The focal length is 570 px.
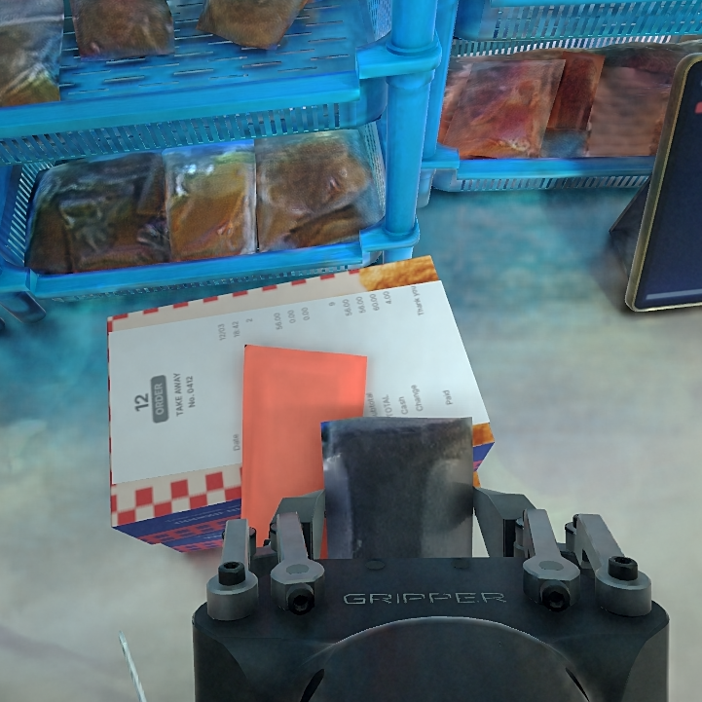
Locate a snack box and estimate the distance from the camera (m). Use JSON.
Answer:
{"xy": [163, 413], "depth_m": 0.276}

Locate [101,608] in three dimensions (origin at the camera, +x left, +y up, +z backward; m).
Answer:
(0.147, -0.152, -0.337)

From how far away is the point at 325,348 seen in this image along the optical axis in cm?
29.0

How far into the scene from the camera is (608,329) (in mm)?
411

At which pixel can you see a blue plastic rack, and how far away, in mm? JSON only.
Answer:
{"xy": [378, 78], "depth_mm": 293}

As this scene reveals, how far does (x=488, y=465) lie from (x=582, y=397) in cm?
8.4

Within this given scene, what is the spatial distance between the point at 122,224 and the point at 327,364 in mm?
228

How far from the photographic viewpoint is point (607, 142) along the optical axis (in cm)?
47.8

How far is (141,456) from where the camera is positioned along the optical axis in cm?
26.7

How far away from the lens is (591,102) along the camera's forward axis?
48.0 cm

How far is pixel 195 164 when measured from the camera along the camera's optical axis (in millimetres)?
424

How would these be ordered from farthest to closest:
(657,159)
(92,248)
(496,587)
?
1. (92,248)
2. (657,159)
3. (496,587)

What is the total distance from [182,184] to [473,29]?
0.22m

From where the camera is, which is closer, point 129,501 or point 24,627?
point 129,501

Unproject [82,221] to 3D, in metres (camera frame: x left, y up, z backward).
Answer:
(0.196, 0.095, -0.415)

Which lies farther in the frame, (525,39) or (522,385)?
(522,385)

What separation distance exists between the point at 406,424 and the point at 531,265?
0.25 m

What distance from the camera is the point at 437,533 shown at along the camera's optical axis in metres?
0.21

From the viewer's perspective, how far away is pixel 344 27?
14.12 inches
